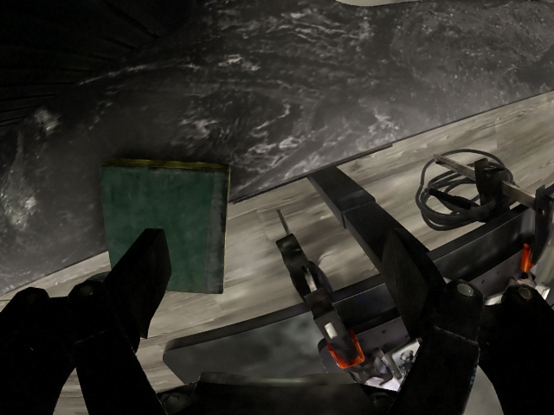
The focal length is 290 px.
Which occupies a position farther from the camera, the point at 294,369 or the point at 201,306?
the point at 201,306

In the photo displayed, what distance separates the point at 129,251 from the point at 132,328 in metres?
0.026

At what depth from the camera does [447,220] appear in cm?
32.4

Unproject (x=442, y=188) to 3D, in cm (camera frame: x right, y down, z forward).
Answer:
(76.6, -8.6, 117.6)

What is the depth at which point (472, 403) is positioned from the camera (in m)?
0.196

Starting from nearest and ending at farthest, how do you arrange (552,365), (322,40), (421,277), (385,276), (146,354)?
(552,365) < (421,277) < (385,276) < (322,40) < (146,354)

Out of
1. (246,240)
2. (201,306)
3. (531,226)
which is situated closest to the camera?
(531,226)

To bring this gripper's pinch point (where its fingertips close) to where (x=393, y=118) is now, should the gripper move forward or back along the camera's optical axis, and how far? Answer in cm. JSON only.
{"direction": "forward", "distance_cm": 4.1}

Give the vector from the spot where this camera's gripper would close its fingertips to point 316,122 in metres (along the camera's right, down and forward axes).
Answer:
(0.023, -0.060, 0.038)

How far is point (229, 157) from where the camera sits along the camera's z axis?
0.523 ft

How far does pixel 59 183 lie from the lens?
0.492ft

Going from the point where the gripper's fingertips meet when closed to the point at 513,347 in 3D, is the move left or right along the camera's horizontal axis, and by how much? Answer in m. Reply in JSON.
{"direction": "right", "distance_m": 0.073}

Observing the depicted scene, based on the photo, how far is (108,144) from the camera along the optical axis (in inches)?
5.79

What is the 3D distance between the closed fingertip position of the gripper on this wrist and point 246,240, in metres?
1.048

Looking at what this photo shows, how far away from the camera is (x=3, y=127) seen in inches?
3.16

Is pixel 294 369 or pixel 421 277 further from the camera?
pixel 294 369

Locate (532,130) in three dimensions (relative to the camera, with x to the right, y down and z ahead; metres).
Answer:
(1.440, -0.431, 1.124)

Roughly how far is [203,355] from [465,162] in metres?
1.355

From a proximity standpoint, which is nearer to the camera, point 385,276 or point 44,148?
point 385,276

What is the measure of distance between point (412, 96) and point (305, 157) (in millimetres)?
79

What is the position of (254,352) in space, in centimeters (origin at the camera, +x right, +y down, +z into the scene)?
(-2.2, 14.4, 26.0)

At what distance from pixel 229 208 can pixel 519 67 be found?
1022mm

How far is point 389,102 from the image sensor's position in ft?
0.515

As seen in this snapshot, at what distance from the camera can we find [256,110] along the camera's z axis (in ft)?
0.497

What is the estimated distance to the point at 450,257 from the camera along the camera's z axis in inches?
9.67

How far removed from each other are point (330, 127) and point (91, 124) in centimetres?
14.2

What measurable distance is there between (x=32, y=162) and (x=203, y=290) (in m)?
0.146
